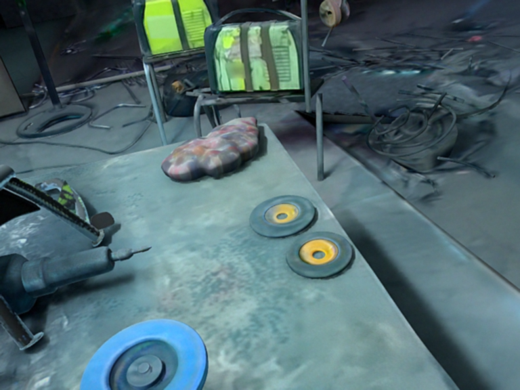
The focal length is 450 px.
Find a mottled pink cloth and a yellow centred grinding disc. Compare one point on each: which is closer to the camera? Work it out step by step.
Mottled pink cloth: at (242, 136), depth ≈ 81.2 cm
Yellow centred grinding disc: at (305, 263), depth ≈ 54.7 cm
Depths: 54.7 < 81.2
Closer: yellow centred grinding disc
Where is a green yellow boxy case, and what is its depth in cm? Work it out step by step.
Position in the image: (248, 59)
Opposite edges: (205, 52), (302, 48)
Apparent size = sqrt((302 - 205)^2 + (52 - 48)^2) = 97 px
Real size ≈ 28.7 cm
Depth = focal length * real size / apparent size = 450 * 28.7 / 97 = 133.1 cm
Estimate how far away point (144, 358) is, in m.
0.36
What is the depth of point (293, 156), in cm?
154.8
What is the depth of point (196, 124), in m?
1.41
